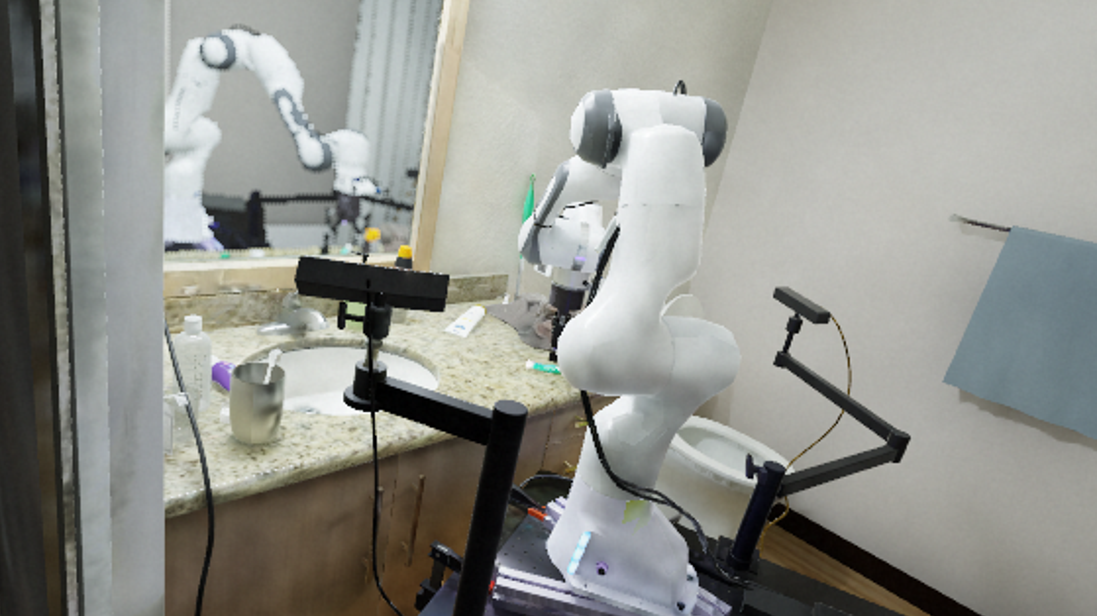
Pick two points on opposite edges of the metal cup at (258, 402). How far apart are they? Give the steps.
Real size ≈ 13.1 cm
Opposite edges: (258, 360), (258, 442)
Apparent size = 442 − 360 = 82 px
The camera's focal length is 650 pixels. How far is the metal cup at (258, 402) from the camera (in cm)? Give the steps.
Depth = focal length × real size / apparent size = 650 × 13.1 / 82 = 103.8 cm
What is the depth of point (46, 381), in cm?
125.1
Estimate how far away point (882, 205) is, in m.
2.211
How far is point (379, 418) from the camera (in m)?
1.168
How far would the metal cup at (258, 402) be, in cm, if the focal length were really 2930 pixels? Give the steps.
Depth = focal length × real size / apparent size = 2930 × 13.1 / 82 = 468.1 cm
